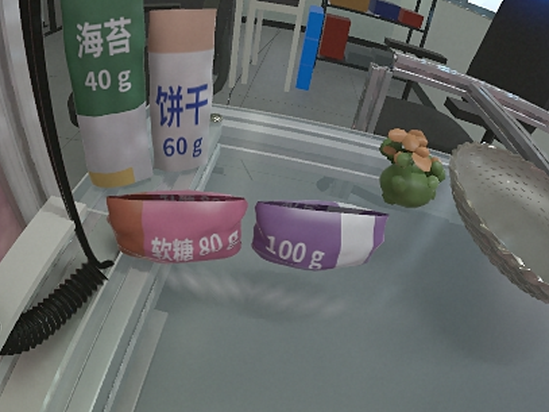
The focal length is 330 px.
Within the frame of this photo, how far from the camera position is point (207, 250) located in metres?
0.137

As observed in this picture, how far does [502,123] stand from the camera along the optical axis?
0.327 m

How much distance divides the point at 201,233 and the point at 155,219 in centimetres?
2.0

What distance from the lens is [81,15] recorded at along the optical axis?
10.9 centimetres

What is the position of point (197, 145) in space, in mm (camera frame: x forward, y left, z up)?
(186, 44, 35)

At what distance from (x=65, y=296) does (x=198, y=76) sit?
4.78 inches

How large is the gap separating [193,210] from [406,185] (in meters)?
0.124

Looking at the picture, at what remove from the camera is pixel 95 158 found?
0.157 meters

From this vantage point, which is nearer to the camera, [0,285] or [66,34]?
[0,285]

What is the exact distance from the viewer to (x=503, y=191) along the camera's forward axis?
0.235 meters

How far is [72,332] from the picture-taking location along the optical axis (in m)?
0.112

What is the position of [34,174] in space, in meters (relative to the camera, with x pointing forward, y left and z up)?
(0.127, 0.113, 0.015)

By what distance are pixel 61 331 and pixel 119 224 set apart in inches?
2.11

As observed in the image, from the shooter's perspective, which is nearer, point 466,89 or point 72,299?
point 72,299

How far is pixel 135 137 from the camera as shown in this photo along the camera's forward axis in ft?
0.526

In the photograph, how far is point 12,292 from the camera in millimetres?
79

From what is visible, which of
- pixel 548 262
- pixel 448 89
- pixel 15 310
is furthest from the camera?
pixel 448 89
